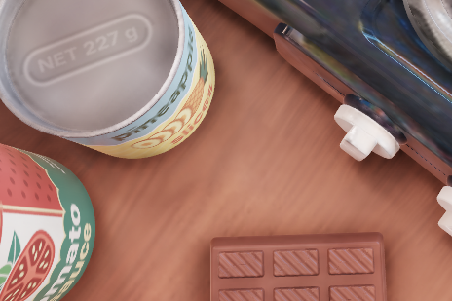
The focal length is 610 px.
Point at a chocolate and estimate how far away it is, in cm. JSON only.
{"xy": [329, 276], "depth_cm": 22.6}
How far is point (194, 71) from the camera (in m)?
0.216
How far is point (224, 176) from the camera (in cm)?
24.6
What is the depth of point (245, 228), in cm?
24.1
